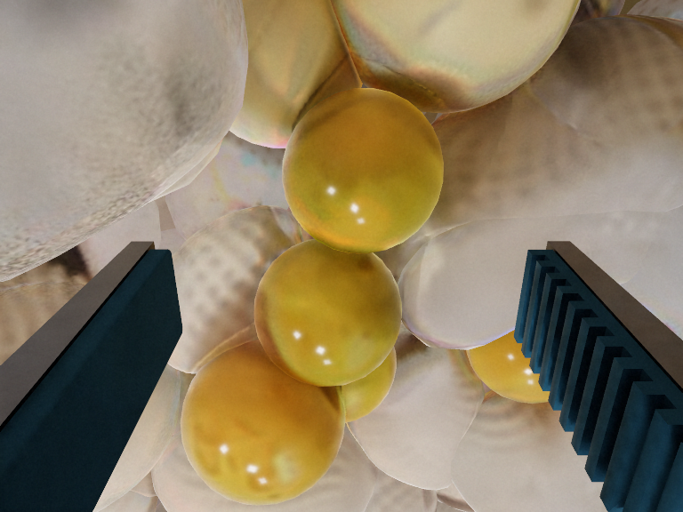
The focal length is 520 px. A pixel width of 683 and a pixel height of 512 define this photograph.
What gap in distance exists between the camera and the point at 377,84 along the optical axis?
162 millimetres

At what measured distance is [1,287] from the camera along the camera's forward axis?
216 millimetres

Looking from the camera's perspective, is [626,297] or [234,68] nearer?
[626,297]

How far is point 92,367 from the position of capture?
0.056 metres

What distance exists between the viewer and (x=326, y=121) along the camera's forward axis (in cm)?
14.2

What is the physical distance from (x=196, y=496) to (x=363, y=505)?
8.1 cm

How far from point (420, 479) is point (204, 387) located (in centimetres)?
12.4

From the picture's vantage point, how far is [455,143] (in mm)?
177

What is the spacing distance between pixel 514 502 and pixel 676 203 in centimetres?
14.0

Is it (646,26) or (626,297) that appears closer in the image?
(626,297)

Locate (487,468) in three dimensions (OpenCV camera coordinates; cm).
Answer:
(6.4, 9.4, 22.9)

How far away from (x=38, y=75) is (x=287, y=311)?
0.097 meters

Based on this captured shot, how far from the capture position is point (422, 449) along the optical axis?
23.7cm

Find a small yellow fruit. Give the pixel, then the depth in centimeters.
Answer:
(361,166), 13.6 centimeters

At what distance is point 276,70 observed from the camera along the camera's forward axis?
149 mm

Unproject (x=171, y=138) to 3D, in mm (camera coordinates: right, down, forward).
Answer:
(-31, -21, 94)

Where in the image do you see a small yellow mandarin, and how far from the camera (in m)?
[314, 286], 0.154 m

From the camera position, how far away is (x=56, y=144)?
7.8cm

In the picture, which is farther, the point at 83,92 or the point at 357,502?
the point at 357,502
